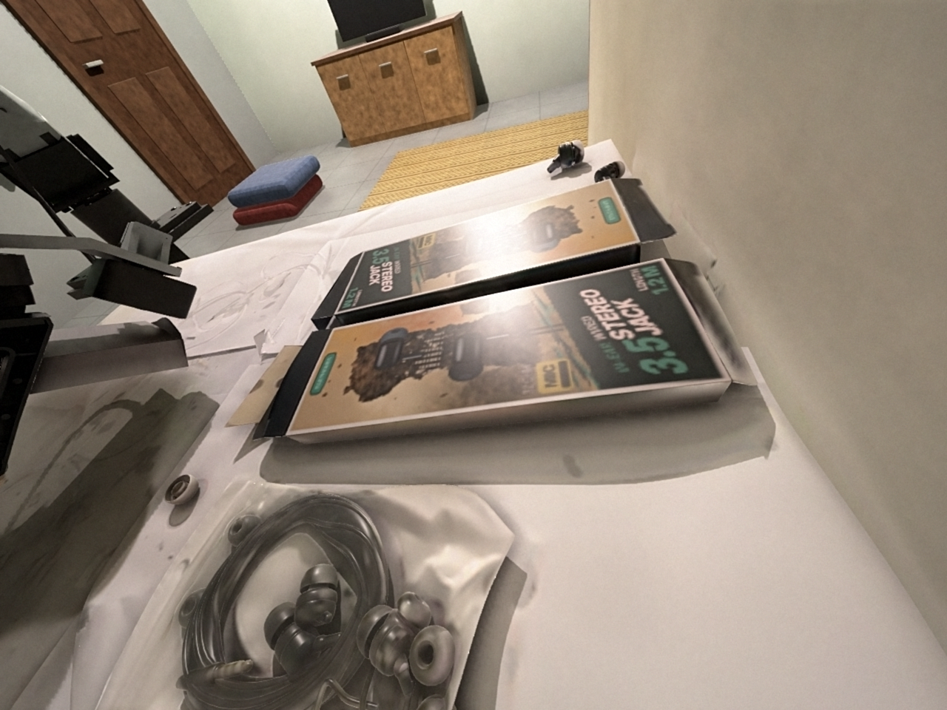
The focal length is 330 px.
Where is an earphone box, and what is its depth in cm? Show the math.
Location: (420, 366)
Endpoints: (262, 375), (730, 325)
Span in the image = √((730 − 262)² + (375 − 325)²) = 471 px
True span ≈ 23.7 cm
Depth = focal length × true span / span in the image = 330 × 23.7 / 471 = 16.6 cm
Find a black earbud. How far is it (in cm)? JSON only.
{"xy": [563, 160], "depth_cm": 27.2}
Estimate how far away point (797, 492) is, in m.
0.096
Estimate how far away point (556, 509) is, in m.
0.114
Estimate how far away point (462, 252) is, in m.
0.207
